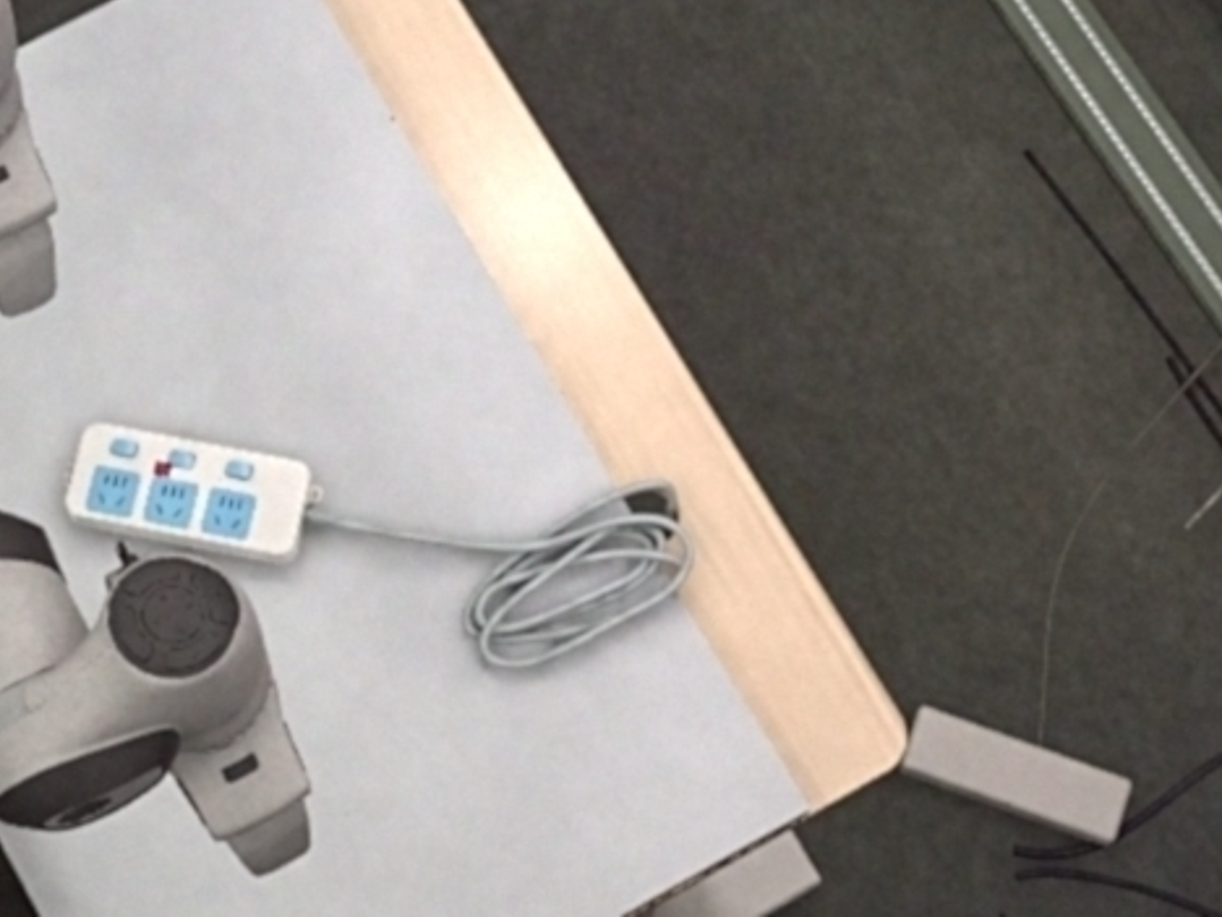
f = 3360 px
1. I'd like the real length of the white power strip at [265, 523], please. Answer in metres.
0.19 m
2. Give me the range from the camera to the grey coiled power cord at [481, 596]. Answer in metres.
2.40 m
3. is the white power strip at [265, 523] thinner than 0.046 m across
Nope
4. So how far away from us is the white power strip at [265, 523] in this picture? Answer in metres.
2.40 m
